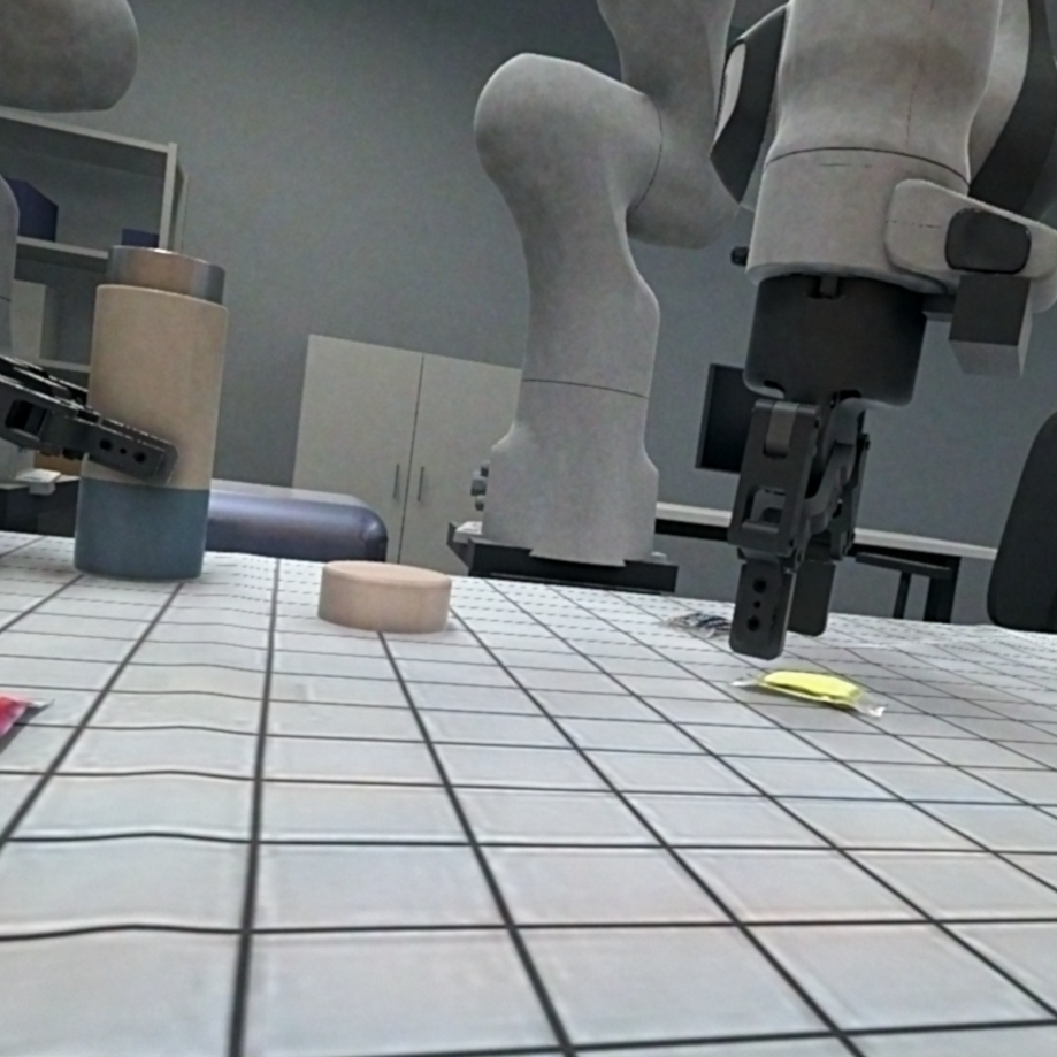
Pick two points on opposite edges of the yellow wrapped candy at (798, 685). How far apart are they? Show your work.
Actual size ≈ 6.6 cm
Edges: (746, 674), (887, 705)
Apparent size = √((887 - 746)² + (705 - 674)²) = 144 px
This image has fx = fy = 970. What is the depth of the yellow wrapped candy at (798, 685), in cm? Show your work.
Depth = focal length · actual size / apparent size = 970 · 6.6 / 144 = 44.5 cm
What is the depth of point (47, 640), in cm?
35.2
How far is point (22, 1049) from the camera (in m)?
0.13
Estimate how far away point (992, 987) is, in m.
0.18
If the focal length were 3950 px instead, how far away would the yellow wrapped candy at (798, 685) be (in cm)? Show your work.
Depth = focal length · actual size / apparent size = 3950 · 6.6 / 144 = 181.0 cm
